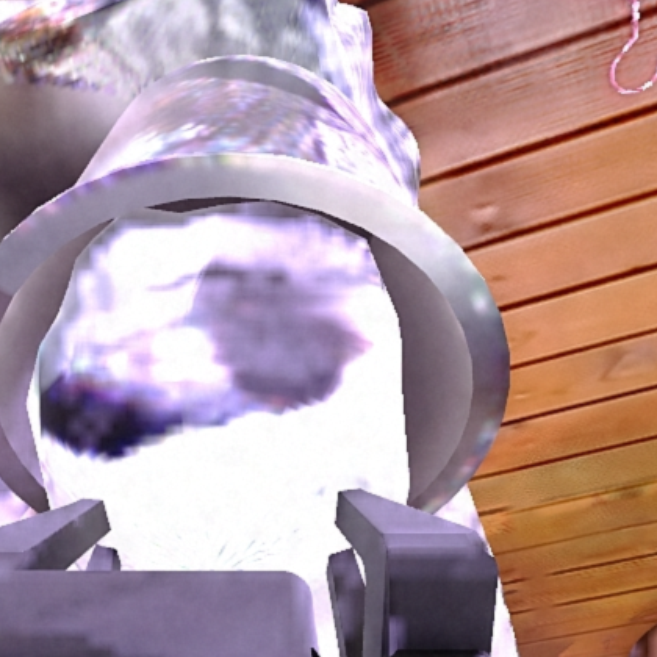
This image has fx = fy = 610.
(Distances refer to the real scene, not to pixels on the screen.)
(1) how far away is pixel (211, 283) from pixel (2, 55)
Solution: roughly 238 millimetres
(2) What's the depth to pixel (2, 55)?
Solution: roughly 291 millimetres
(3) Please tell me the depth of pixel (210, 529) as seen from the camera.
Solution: roughly 159 millimetres
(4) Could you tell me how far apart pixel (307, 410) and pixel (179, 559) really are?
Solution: roughly 61 millimetres
